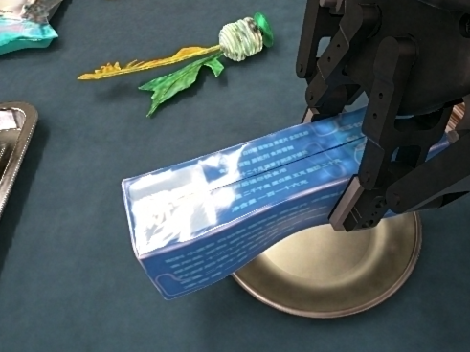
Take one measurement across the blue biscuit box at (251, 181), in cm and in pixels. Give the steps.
Actual span ≈ 5.8 cm
Edge pixels: (240, 144), (271, 245)
Span in pixels = sqrt((271 - 240)^2 + (245 - 144)^2) = 106 px
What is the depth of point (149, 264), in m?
0.201
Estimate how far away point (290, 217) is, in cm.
21.8
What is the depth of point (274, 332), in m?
0.262
